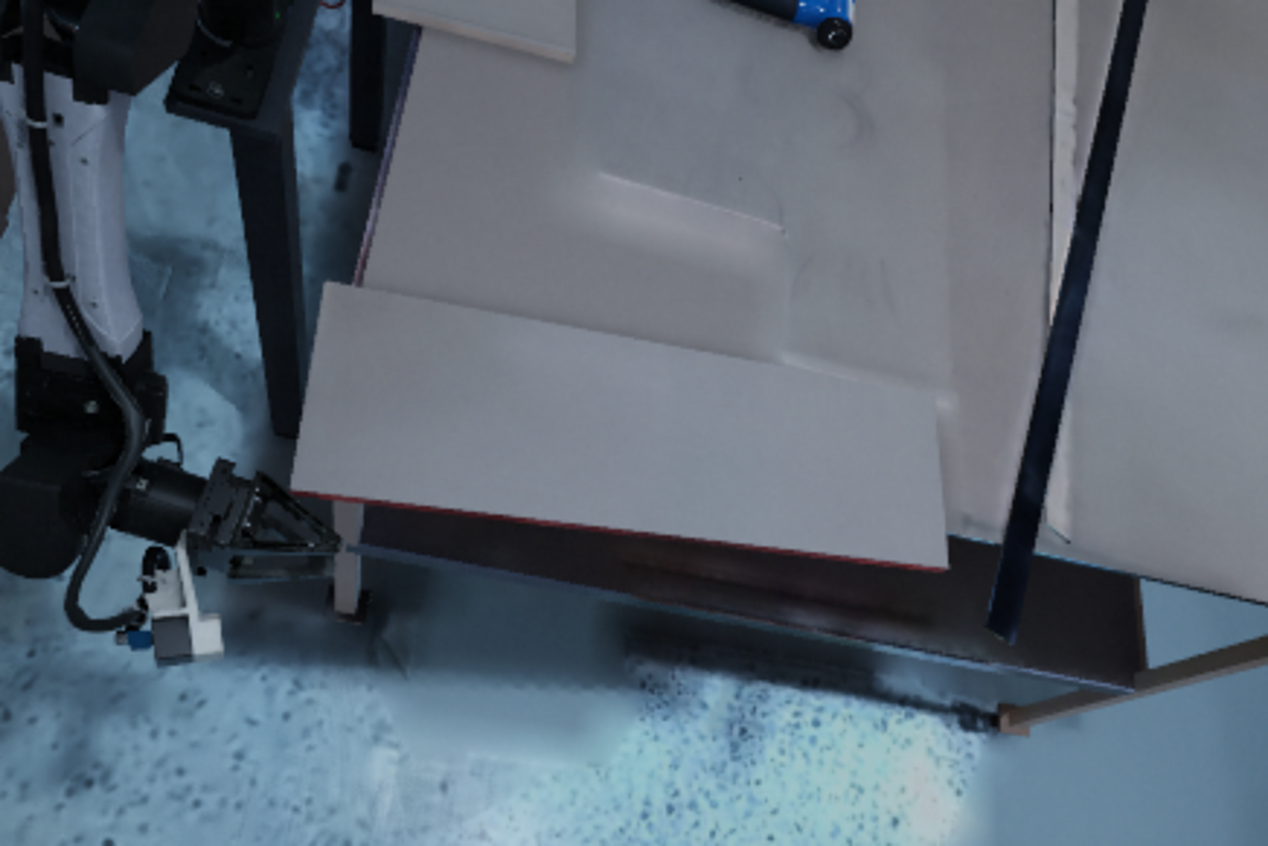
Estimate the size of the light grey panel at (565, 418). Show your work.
Real size ≈ 60.4 cm
Edges: (305, 388), (938, 463)
Size in pixels = √((938 − 305)² + (463 − 388)²) = 637 px
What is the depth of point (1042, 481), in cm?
101.9
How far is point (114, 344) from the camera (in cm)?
62.8
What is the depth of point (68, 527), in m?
0.62
